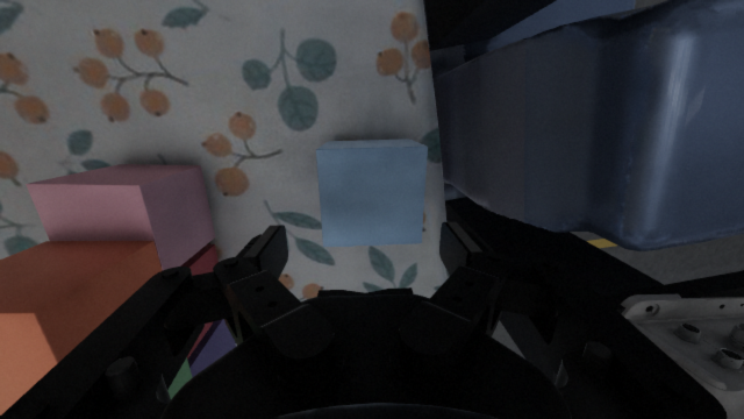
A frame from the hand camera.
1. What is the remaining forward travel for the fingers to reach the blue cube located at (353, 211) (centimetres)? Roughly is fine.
3 centimetres
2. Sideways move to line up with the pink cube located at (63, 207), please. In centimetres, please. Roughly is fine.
19 centimetres to the left
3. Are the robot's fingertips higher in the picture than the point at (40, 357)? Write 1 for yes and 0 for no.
1
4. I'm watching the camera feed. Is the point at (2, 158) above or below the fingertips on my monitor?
above
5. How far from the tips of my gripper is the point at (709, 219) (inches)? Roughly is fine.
13 inches
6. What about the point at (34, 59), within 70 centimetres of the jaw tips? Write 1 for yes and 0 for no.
1
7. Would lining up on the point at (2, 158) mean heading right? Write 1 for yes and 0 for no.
0
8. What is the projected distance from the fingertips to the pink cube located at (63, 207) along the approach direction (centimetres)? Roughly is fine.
3 centimetres
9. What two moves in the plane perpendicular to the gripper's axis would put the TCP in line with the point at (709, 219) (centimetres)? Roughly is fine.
31 centimetres to the right / 2 centimetres down
